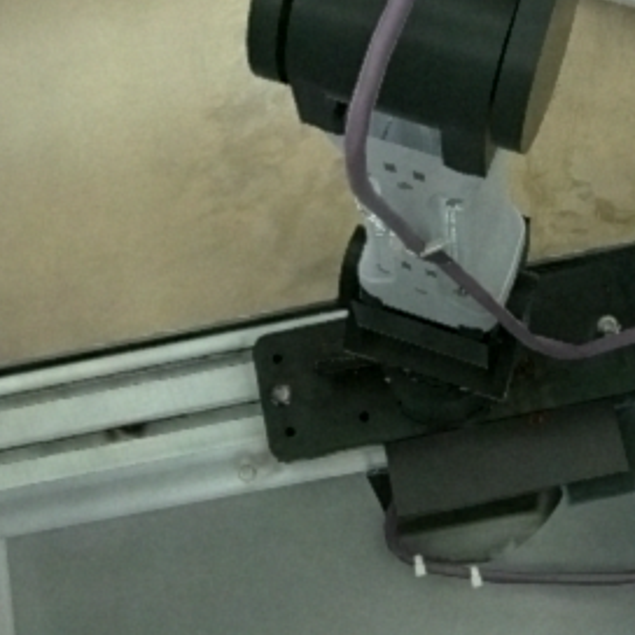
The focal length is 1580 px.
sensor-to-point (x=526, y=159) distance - 887 mm
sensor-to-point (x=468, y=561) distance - 877 mm
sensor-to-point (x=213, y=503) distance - 872 mm
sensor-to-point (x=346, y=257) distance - 739 mm
